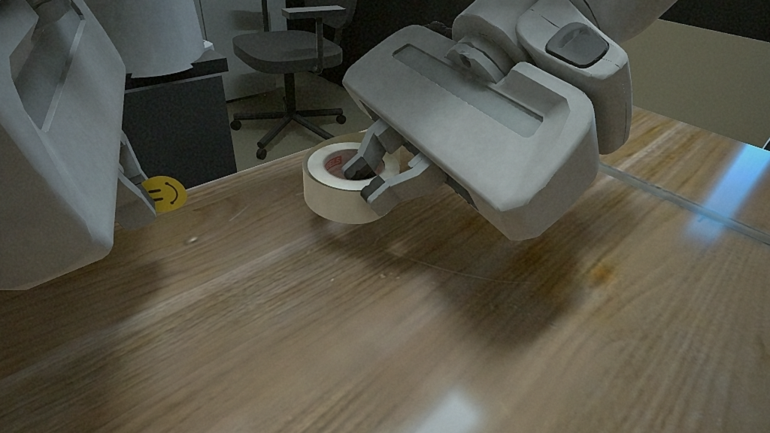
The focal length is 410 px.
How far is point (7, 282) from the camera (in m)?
0.132
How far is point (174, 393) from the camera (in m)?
0.205
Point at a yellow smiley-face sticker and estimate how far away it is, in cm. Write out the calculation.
Position in the image: (161, 192)
Edge pixels: (152, 199), (181, 183)
Apparent span = sqrt((181 - 152)^2 + (199 - 183)^2) = 33 px
True span ≈ 1.9 cm
Depth = focal length * true span / apparent span = 410 * 1.9 / 33 = 23.6 cm
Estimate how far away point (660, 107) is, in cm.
151.5
